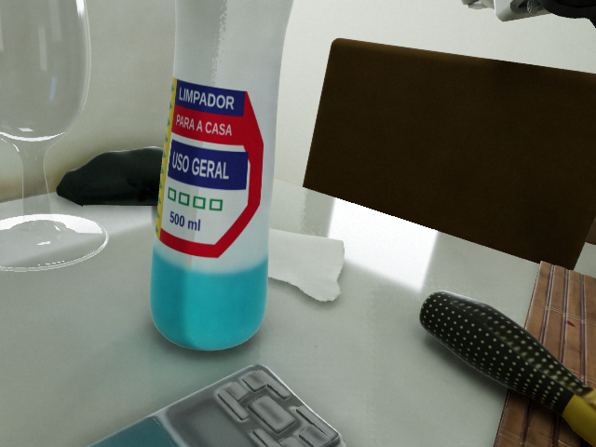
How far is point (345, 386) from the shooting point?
0.767 feet

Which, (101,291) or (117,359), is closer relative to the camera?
(117,359)

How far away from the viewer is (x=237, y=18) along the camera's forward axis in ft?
0.597

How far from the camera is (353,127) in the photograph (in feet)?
2.404

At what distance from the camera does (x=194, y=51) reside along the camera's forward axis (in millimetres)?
190

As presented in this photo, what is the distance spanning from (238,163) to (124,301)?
13.3 cm

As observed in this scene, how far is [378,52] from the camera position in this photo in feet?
2.263

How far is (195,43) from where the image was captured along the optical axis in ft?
0.618

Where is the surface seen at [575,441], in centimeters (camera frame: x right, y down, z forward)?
(13.7, 10.8, 21.7)

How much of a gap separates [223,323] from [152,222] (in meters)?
0.190

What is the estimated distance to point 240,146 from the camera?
0.665 feet

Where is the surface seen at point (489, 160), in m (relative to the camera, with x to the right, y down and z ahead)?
(0.273, -0.090, 0.630)

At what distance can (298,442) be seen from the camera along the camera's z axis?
0.565 feet

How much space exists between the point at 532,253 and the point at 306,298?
44.8 cm

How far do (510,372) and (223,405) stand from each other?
0.154m

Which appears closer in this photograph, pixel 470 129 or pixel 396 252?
pixel 396 252

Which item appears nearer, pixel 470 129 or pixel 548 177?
pixel 548 177

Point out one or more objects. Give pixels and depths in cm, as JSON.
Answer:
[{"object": "cleaner bottle", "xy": [206, 112], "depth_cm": 19.5}, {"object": "torn white paper towel", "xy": [320, 277], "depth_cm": 33.0}]
